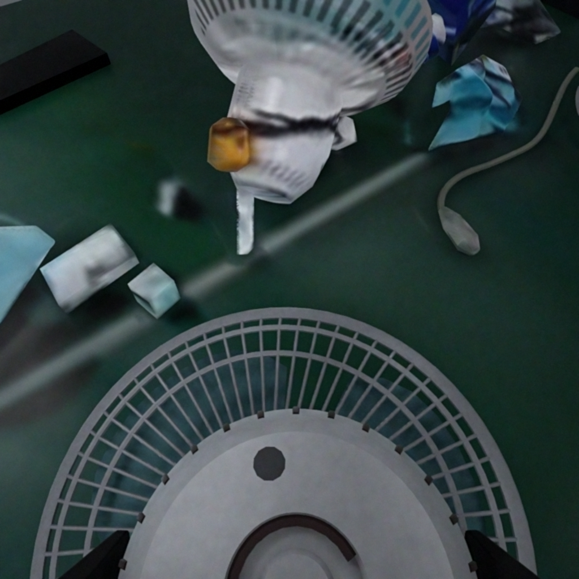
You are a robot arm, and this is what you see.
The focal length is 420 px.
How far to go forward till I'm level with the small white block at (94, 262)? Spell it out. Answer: two hundred forty-nine millimetres
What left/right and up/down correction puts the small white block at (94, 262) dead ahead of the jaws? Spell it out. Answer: left: one hundred sixty millimetres; up: twenty millimetres
